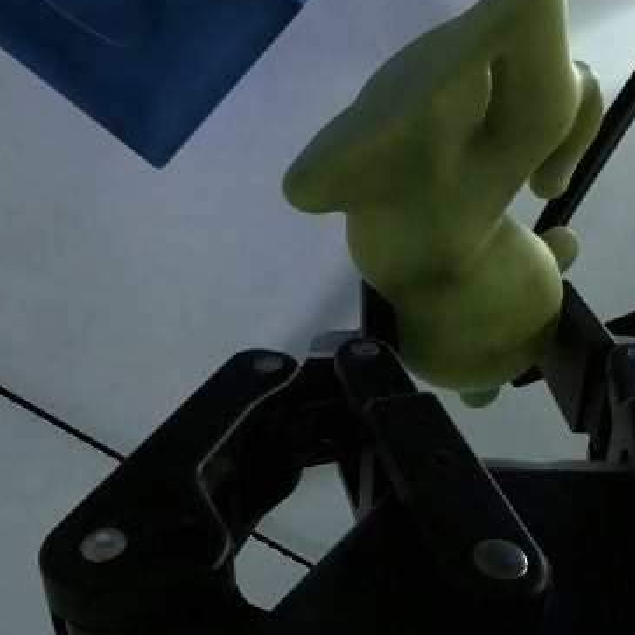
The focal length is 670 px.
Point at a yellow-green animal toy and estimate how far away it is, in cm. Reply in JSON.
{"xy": [469, 286], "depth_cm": 14.1}
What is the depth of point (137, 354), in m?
0.624
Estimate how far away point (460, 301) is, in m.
0.142
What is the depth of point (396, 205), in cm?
13.1
